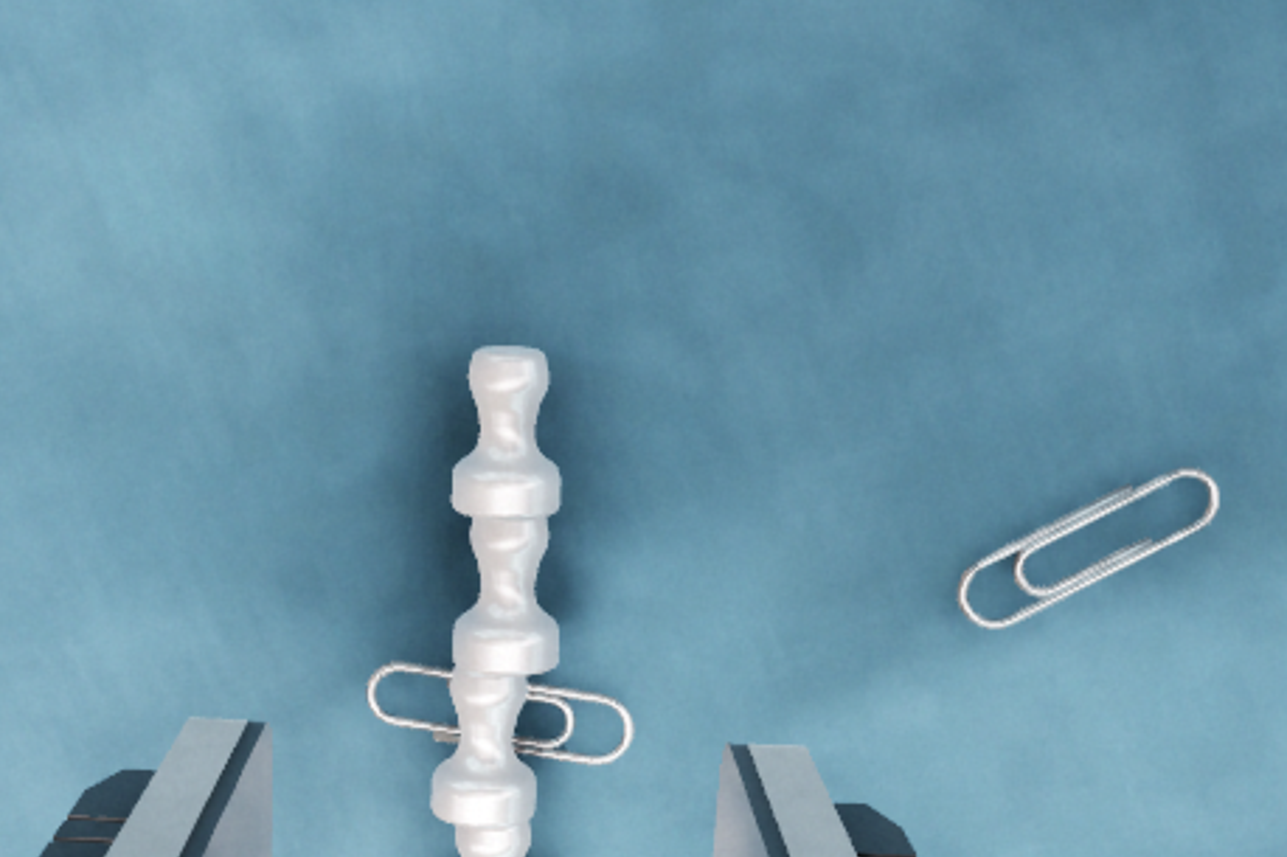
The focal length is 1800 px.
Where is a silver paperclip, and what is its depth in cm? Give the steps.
Location: (1024, 549)
Endpoints: (961, 608), (1213, 482)
Size in pixels = √((1213 − 961)² + (608 − 482)²) = 282 px
Physical size ≈ 2.8 cm
Distance = focal length × physical size / size in pixels = 1800 × 2.8 / 282 = 17.9 cm
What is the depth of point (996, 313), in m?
0.180
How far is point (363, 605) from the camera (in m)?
0.188
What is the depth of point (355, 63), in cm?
17.5
